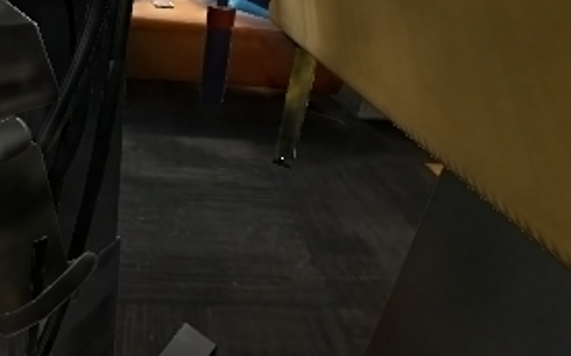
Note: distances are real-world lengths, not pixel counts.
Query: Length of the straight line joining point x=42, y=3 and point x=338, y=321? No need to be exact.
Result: approximately 0.94 meters
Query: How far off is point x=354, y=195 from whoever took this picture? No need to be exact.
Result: approximately 1.45 meters
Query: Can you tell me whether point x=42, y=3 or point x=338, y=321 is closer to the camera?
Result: point x=42, y=3
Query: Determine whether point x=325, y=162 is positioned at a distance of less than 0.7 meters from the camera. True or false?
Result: false
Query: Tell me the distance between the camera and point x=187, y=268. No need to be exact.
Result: approximately 0.99 meters
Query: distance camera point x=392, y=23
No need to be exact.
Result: approximately 0.08 meters
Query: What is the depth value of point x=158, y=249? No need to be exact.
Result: approximately 1.01 meters
